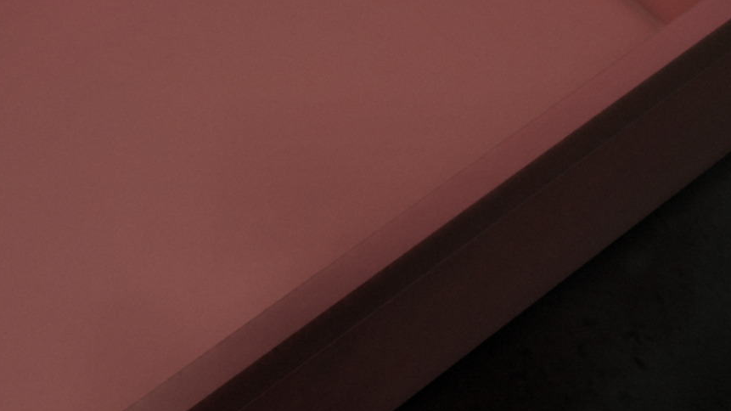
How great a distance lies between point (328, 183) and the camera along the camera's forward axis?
0.750ft

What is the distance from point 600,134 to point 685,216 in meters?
0.111

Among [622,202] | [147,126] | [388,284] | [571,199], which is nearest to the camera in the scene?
[388,284]

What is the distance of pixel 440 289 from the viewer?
14.5cm

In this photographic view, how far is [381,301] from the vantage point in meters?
0.121

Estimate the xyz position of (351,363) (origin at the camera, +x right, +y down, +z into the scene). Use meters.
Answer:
(-0.002, 0.022, 0.145)

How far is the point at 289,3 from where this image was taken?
0.826 ft

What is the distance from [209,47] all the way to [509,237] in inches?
4.72

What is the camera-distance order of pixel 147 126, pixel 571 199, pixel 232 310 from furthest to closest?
1. pixel 147 126
2. pixel 232 310
3. pixel 571 199

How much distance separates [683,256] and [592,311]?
0.079 ft

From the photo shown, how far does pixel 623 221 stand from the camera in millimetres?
209

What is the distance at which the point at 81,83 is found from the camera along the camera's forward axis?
0.241m

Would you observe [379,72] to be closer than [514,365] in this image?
No

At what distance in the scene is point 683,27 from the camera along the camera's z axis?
125mm

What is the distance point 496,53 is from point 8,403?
0.432ft

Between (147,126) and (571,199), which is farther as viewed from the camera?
(147,126)

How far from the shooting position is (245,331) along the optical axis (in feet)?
0.352

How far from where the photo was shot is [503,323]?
212 mm

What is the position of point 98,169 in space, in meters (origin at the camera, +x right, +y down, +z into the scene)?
(-0.059, -0.008, 0.231)

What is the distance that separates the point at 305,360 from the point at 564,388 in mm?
107

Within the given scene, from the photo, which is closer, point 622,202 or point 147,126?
point 622,202

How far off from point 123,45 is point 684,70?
0.152m

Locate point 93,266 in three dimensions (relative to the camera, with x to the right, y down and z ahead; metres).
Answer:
(-0.057, 0.013, 0.219)
